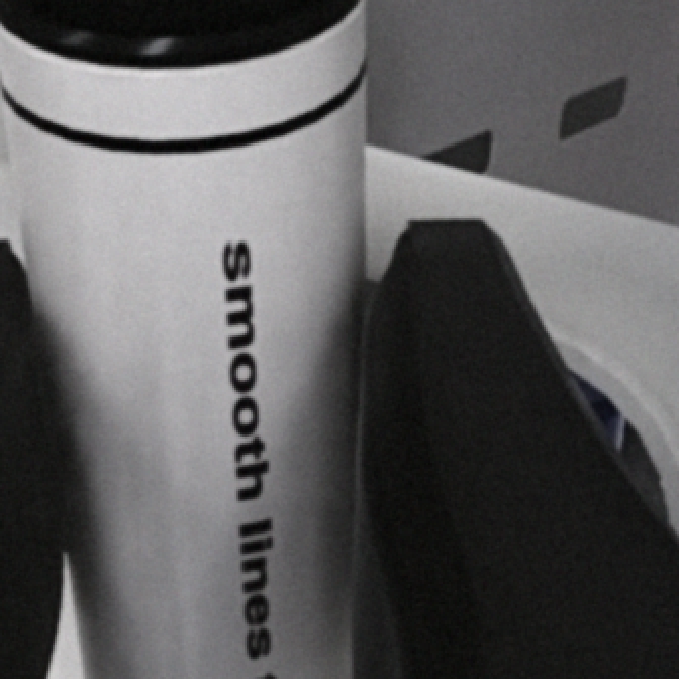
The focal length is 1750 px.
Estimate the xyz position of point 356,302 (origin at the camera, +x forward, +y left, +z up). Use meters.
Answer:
(0.084, -0.001, 0.002)

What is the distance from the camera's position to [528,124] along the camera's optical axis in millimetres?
251

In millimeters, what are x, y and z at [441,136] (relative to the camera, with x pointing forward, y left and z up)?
(232, -14, 27)

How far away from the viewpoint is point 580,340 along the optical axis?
101mm

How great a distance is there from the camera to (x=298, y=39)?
0.237ft

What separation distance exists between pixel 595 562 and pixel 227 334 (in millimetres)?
26

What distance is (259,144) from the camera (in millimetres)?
74

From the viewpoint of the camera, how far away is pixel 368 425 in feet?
0.22

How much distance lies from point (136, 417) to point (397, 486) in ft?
0.07

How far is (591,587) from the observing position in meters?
0.06

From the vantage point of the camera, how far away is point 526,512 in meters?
0.06

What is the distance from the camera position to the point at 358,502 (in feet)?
0.22

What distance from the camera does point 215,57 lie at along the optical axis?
0.07m

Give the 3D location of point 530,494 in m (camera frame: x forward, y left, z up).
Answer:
(0.062, -0.007, -0.005)
